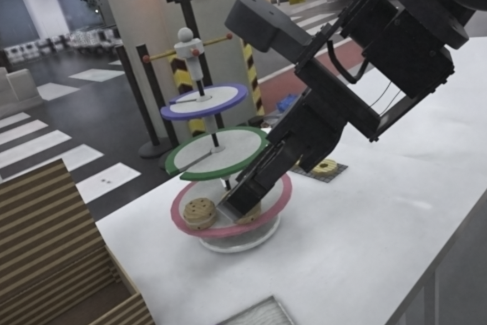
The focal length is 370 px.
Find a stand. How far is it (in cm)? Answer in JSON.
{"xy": [187, 45], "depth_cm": 52.4}
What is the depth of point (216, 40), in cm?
55.1
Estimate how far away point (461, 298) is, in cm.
128.8
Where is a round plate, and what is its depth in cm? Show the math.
Pixel: (222, 100)
Edges: (161, 113), (247, 90)
Span in pixels = sqrt((247 - 161)^2 + (113 - 90)^2) = 89 px
Real span ≈ 13.7 cm
Distance from the camera = focal length * real span / span in pixels = 370 * 13.7 / 89 = 57.0 cm
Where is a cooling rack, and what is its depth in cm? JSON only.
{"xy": [326, 178], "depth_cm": 75.2}
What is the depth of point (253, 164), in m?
0.46
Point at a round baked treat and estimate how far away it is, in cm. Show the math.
Pixel: (198, 218)
Edges: (184, 219), (216, 208)
Span in pixels = sqrt((216 - 184)^2 + (219 - 208)^2) = 34 px
Real span ≈ 5.2 cm
Distance from the camera = focal length * real span / span in pixels = 370 * 5.2 / 34 = 56.6 cm
